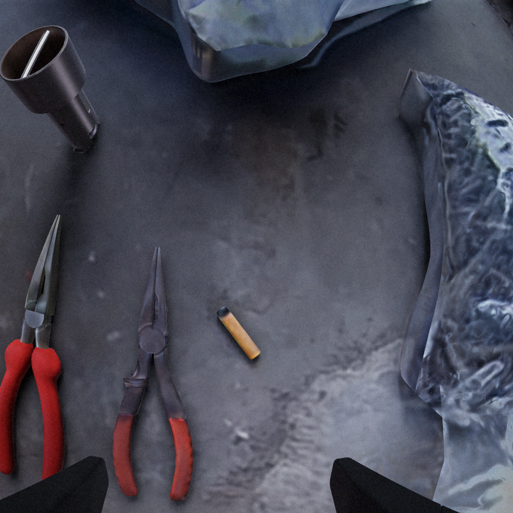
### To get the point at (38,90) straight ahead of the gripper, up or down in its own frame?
Up.

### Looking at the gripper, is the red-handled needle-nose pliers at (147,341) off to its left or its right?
Left.

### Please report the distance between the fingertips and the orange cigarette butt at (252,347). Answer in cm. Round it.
12 cm.

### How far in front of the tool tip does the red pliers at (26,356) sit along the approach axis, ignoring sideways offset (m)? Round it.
0.10 m.

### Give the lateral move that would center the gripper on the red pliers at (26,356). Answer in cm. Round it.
13 cm to the left.

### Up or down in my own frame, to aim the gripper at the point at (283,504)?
Down.

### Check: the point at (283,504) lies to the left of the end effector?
No.

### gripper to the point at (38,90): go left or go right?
Left.

